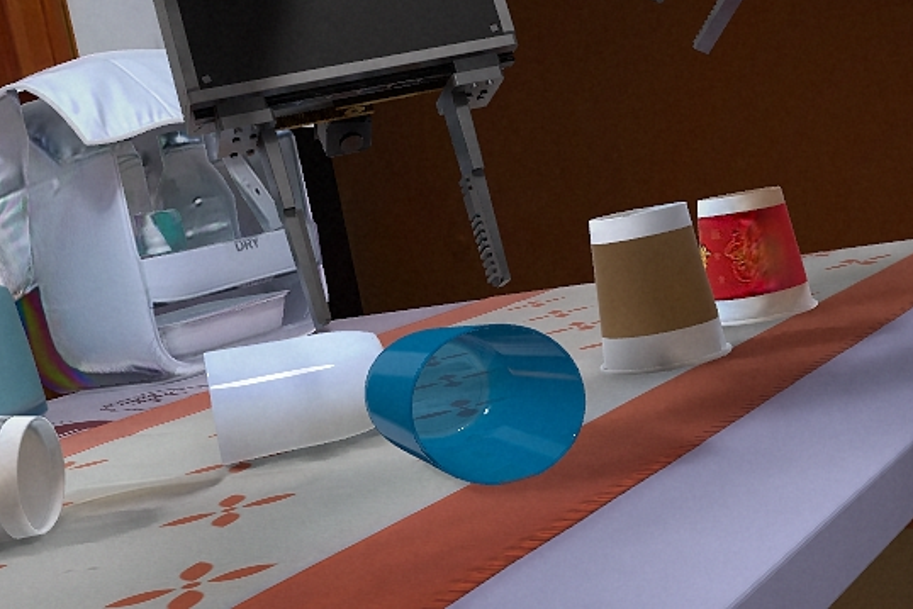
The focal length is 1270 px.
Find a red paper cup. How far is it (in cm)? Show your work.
Position in the image: (754, 290)
Endpoints: (733, 193), (771, 320)
Size in pixels = √((771 - 733)² + (320 - 193)²) = 133 px
Physical size ≈ 8.2 cm
Distance = focal length × physical size / size in pixels = 1270 × 8.2 / 133 = 78.3 cm
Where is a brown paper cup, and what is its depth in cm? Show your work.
Position in the image: (642, 270)
Endpoints: (641, 208), (668, 371)
Size in pixels = √((668 - 641)² + (371 - 208)²) = 165 px
Physical size ≈ 8.7 cm
Distance = focal length × physical size / size in pixels = 1270 × 8.7 / 165 = 67.0 cm
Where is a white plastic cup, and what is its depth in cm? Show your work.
Position in the image: (272, 407)
Endpoints: (290, 339), (308, 445)
Size in pixels = √((308 - 290)² + (445 - 339)²) = 108 px
Physical size ≈ 5.6 cm
Distance = focal length × physical size / size in pixels = 1270 × 5.6 / 108 = 65.9 cm
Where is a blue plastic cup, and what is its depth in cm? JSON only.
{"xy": [448, 391], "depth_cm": 59.4}
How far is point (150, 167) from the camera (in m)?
1.33
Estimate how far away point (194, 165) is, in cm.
124.0
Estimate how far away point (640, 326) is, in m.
0.68
